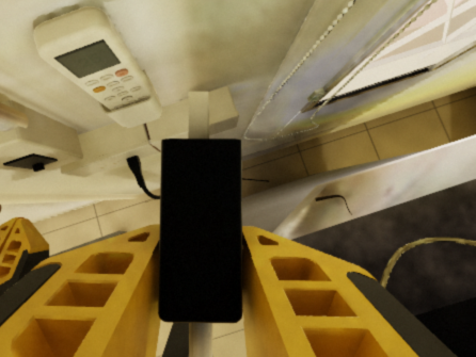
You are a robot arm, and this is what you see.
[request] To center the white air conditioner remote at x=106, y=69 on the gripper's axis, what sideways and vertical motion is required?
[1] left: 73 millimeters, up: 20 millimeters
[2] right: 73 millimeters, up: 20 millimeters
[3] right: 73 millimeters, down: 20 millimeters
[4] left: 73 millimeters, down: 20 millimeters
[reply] 1
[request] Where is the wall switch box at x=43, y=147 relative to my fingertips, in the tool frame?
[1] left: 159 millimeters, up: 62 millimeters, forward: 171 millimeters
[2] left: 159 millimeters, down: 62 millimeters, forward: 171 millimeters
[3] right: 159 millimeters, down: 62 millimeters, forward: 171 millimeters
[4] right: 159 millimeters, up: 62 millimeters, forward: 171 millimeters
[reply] 2
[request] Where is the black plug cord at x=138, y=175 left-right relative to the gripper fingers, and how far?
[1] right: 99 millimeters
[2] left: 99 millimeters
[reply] 2
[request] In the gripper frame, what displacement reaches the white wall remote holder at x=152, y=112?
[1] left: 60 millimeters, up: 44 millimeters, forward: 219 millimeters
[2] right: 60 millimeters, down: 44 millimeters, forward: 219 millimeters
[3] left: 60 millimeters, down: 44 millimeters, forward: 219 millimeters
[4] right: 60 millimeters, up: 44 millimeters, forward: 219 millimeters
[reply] 3
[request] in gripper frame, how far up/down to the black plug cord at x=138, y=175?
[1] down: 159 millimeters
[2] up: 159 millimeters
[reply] 1
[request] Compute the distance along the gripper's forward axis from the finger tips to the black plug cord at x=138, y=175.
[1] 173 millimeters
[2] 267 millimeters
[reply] 2
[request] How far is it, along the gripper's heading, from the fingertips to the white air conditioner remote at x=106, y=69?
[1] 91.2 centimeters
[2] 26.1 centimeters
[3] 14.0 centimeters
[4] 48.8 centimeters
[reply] 3
